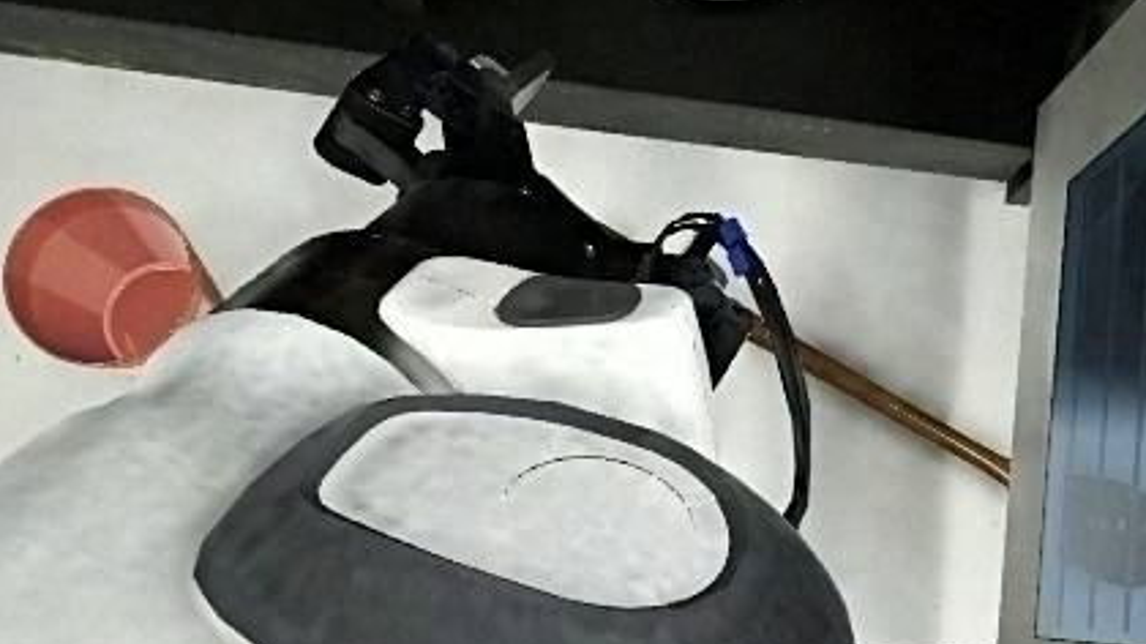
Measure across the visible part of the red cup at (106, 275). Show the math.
Actual size ≈ 7.5 cm
Edge pixels: (32, 340), (172, 218)
Size in the image = √((172 - 32)² + (340 - 218)²) = 186 px
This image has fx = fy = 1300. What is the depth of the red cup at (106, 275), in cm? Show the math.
Distance from the camera = focal length × actual size / size in the image = 1300 × 7.5 / 186 = 52.4 cm
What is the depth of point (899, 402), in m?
0.635
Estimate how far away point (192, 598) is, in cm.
21.2
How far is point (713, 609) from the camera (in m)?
0.205
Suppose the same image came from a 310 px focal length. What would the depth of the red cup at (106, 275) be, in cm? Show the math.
Distance from the camera = focal length × actual size / size in the image = 310 × 7.5 / 186 = 12.5 cm
